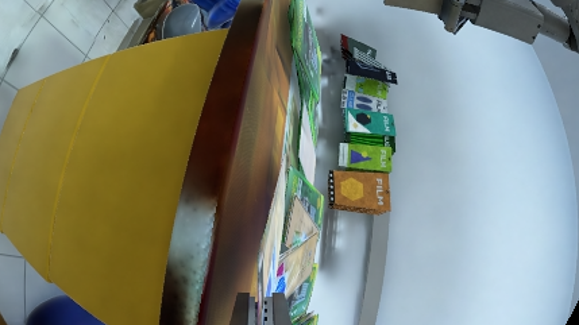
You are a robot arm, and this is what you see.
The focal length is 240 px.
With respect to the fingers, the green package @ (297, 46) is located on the right.
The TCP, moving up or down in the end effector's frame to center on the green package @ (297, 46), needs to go 0.137 m up.
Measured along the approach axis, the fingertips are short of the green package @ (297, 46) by 0.159 m.
